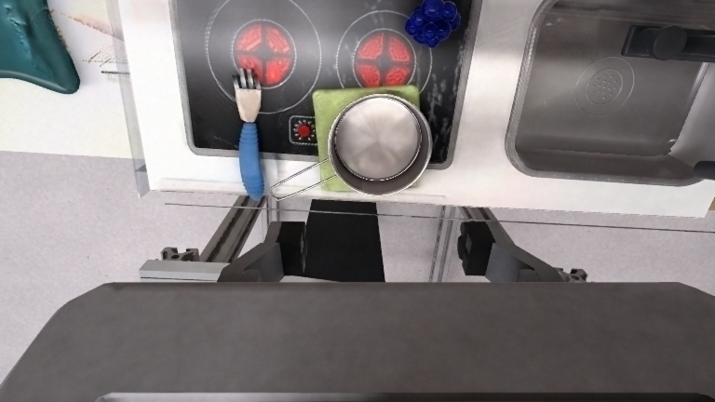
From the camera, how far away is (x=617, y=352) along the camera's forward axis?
9.9 centimetres

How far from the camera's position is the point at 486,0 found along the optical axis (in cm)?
35.3

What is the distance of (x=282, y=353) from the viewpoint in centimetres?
9.9

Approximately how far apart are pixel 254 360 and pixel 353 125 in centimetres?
31.6

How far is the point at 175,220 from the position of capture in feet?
3.42

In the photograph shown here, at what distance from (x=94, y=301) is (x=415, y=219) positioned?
96.0 cm

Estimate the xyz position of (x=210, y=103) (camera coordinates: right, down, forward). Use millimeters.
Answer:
(-147, -97, 387)

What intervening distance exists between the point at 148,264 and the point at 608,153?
0.54 metres

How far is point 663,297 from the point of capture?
0.11 meters

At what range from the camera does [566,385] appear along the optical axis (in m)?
0.09

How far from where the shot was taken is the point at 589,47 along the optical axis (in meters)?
0.42

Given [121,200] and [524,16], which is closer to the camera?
[524,16]

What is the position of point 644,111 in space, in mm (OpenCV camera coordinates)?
(334, -105, 449)

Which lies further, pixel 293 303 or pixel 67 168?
pixel 67 168

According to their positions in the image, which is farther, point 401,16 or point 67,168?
point 67,168

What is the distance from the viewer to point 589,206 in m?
0.44

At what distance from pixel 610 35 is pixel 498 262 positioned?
39.6 cm
